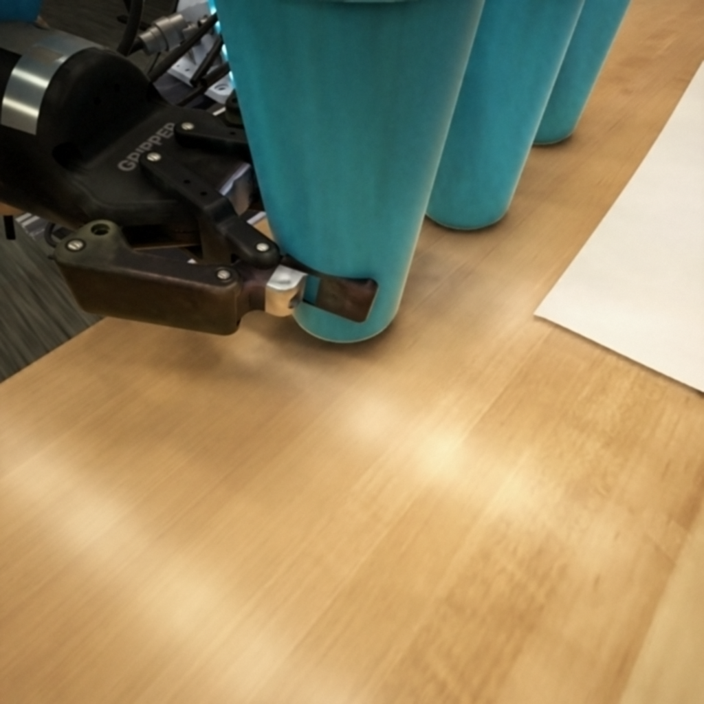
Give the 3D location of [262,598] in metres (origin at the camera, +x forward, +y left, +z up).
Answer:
(0.142, 0.030, -0.084)

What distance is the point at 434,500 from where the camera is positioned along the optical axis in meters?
0.159

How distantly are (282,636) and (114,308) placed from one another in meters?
0.125

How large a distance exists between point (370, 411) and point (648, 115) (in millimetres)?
340

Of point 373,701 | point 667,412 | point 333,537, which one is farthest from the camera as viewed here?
point 667,412

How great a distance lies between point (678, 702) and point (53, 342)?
1913 mm

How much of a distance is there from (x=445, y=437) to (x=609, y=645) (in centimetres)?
8.2

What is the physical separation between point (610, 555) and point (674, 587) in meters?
0.020

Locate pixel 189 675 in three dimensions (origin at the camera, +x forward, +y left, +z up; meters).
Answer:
(0.131, 0.051, -0.101)

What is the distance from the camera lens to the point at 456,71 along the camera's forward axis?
0.110 m

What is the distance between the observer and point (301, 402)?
188 millimetres

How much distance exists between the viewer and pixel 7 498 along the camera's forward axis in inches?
6.61

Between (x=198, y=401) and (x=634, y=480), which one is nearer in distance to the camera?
(x=634, y=480)

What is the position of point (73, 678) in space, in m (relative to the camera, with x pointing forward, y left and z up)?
(0.132, 0.087, -0.103)

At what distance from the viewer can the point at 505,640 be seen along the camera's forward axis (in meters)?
0.132

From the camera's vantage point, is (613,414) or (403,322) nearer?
(613,414)

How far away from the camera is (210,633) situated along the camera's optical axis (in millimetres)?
137

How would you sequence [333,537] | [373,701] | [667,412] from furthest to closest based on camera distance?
1. [667,412]
2. [333,537]
3. [373,701]

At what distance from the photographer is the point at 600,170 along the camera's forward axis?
286 millimetres

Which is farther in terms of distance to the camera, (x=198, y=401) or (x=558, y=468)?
(x=198, y=401)

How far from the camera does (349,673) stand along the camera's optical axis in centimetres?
12.9

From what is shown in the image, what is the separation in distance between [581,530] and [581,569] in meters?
0.013

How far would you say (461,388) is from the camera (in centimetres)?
18.8
